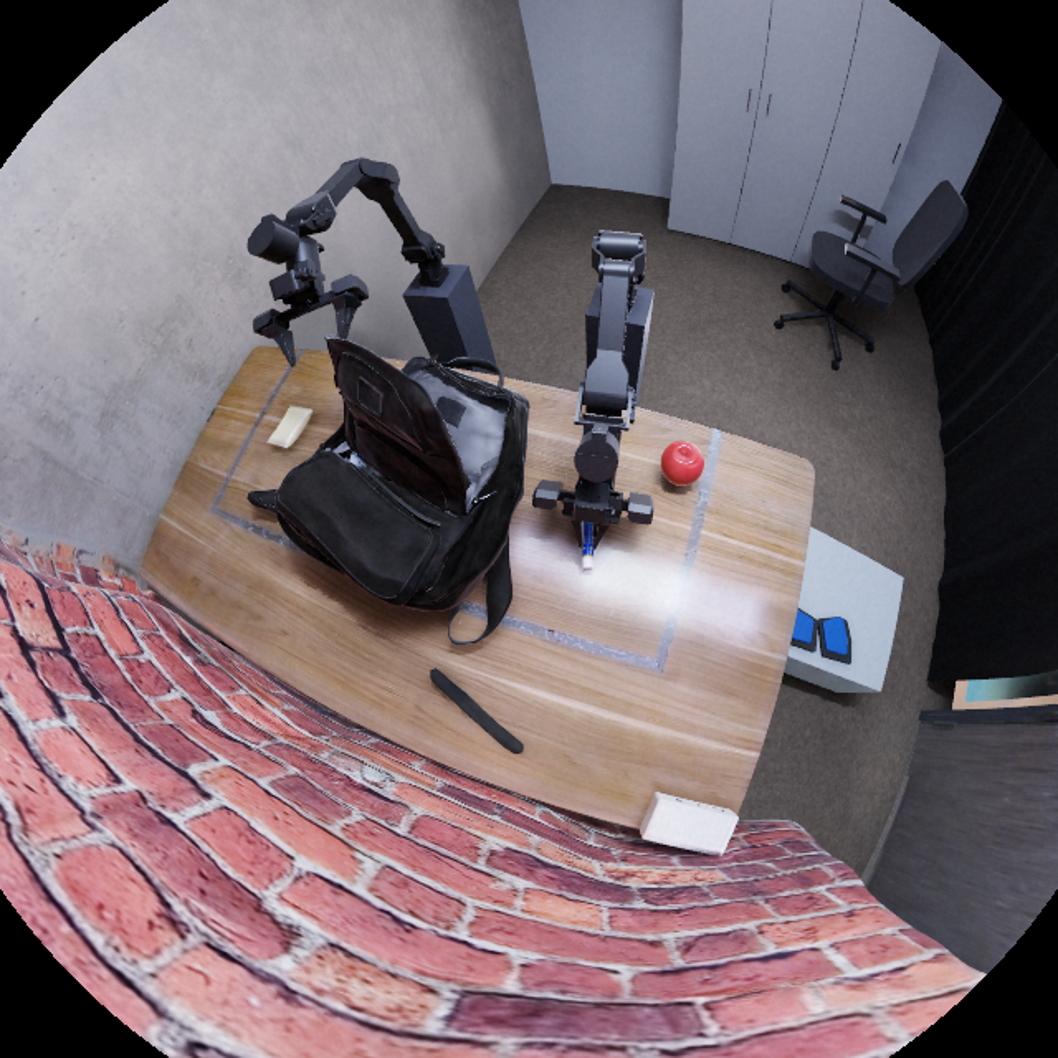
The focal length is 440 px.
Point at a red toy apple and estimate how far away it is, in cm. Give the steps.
Pixel: (680, 471)
Edges: (682, 441), (682, 485)
Span in the image = 485 - 441 = 44 px
Physical span: about 7.5 cm
Distance = focal length * physical span / span in the image = 440 * 7.5 / 44 = 75.0 cm
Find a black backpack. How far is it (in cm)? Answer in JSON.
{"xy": [437, 503], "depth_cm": 64.5}
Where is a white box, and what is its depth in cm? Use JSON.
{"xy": [676, 817], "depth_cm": 53.8}
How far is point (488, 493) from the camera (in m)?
0.672
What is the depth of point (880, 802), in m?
1.128
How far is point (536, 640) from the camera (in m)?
0.703
